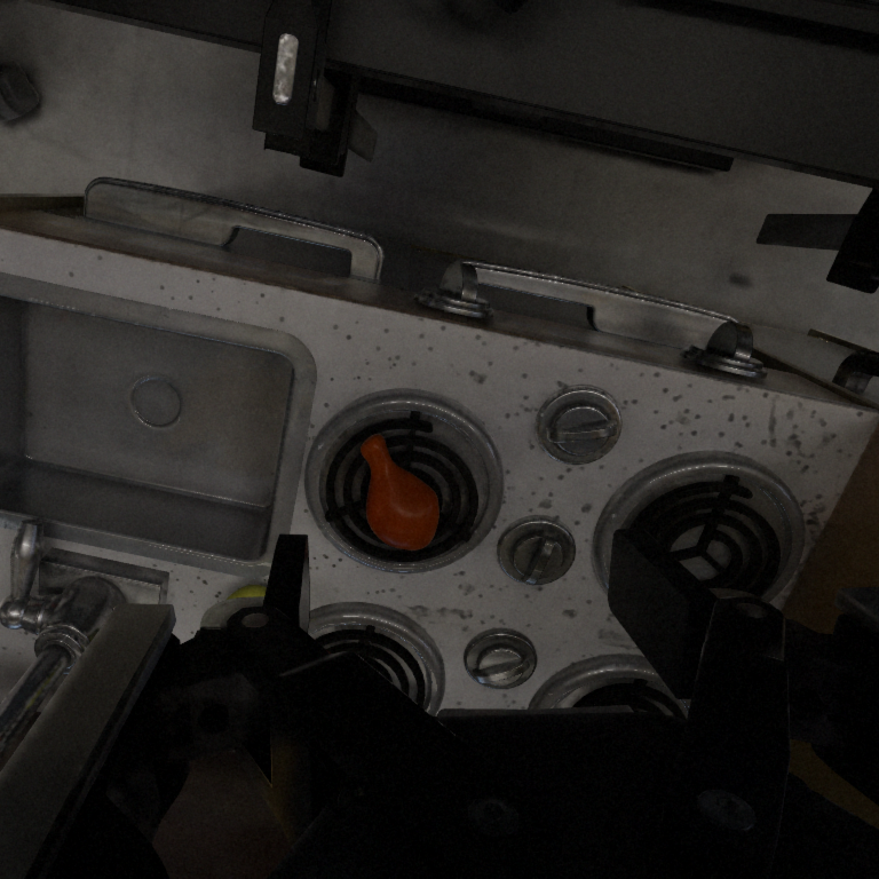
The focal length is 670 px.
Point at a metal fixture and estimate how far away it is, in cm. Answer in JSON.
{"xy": [460, 287], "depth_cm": 44.0}
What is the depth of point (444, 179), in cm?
90.3
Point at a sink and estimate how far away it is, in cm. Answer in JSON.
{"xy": [39, 359], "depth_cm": 51.4}
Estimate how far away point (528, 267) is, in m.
0.936
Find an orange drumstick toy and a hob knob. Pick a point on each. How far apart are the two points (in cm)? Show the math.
Orange drumstick toy: at (393, 491), depth ~ 41.4 cm
Hob knob: at (537, 559), depth ~ 44.7 cm
Difference in the image plane ~ 10.9 cm
Depth difference = 44.7 - 41.4 = 3.3 cm
Straight-line distance = sqrt(difference in the image plane**2 + depth difference**2) = sqrt(10.9**2 + 3.3**2) = 11.4 cm
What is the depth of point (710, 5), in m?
0.221
